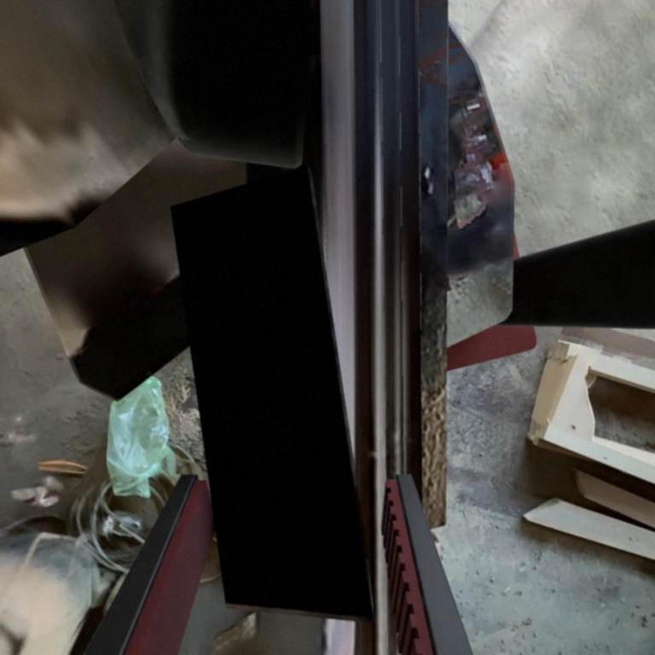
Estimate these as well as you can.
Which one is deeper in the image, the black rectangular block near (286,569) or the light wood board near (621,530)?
The light wood board lies farther out.

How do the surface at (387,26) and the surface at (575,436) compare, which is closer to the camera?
The surface at (387,26) is in front.

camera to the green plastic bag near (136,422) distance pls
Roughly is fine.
About 108cm.

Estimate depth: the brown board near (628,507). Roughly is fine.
About 126cm from the camera.

